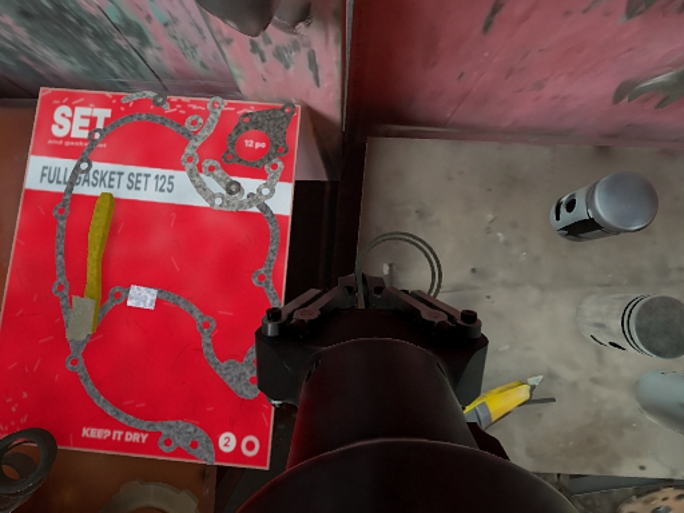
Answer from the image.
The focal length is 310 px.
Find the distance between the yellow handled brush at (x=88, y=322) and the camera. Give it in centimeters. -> 24.1 cm
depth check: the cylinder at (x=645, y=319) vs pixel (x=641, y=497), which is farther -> Pixel (x=641, y=497)
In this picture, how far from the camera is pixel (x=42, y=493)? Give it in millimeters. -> 242 mm
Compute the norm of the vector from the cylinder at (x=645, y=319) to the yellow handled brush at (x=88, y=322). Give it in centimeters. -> 46.8 cm
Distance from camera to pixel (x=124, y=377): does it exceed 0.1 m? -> Yep
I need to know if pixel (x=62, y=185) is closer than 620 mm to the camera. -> Yep
